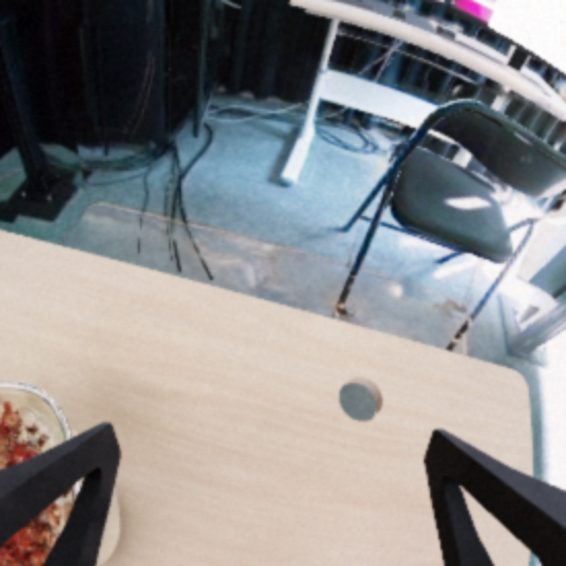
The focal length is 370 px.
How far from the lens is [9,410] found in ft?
0.641

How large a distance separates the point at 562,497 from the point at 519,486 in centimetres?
1.0

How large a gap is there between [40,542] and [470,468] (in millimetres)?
232

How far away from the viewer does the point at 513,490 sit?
0.057 metres

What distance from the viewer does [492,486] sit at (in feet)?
0.212

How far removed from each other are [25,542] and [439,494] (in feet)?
0.764

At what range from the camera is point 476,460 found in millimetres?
74

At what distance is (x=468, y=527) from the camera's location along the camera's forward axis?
0.077 meters

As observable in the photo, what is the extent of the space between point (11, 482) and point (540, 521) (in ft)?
0.347

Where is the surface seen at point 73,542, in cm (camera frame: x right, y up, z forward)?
(-5.8, -6.9, 7.2)

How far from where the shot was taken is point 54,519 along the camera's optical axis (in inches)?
6.14

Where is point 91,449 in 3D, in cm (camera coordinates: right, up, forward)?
(-5.3, -4.5, 8.5)

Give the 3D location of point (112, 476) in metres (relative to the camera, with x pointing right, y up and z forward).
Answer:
(-0.053, -0.059, 0.094)

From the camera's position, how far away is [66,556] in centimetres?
6.8

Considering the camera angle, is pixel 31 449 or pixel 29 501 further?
pixel 31 449

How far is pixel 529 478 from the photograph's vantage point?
0.061 meters

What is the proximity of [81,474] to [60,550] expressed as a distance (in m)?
0.025

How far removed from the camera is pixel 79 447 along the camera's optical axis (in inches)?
3.09

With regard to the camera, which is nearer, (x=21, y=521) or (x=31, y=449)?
(x=21, y=521)

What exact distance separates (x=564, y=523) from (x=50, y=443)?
0.872 feet
